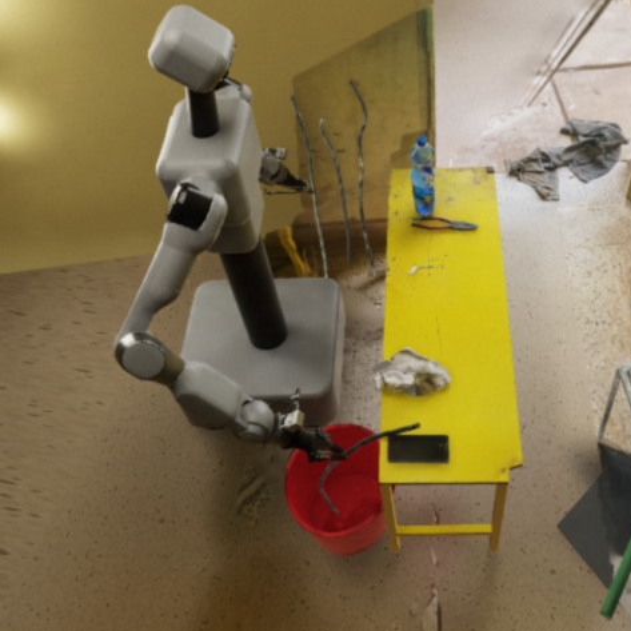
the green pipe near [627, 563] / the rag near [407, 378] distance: 2 feet
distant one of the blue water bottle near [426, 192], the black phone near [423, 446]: The blue water bottle
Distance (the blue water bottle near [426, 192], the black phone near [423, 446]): 3 feet
